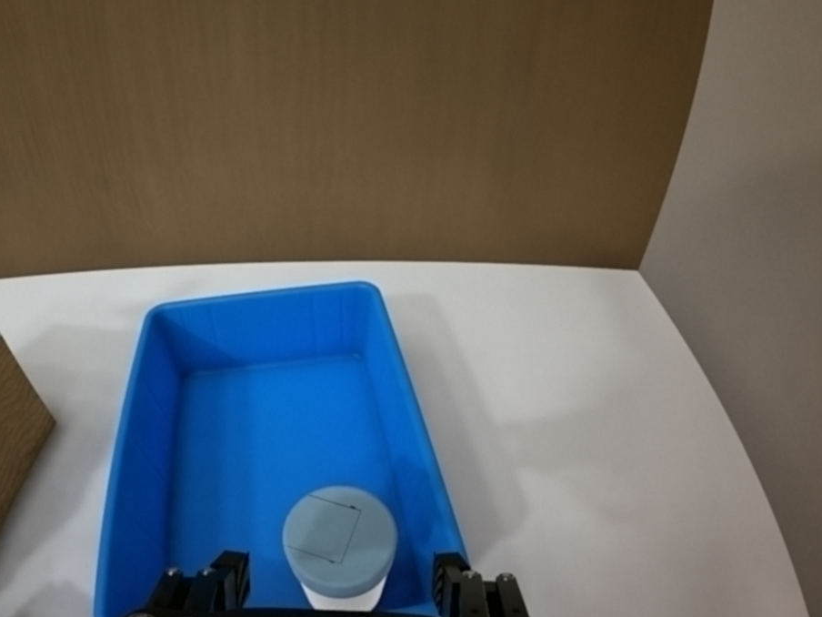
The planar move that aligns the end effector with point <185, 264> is 18.7 cm to the left and 20.7 cm up.
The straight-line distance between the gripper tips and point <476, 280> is 37.2 cm.
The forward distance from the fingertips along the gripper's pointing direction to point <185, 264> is 31.9 cm.
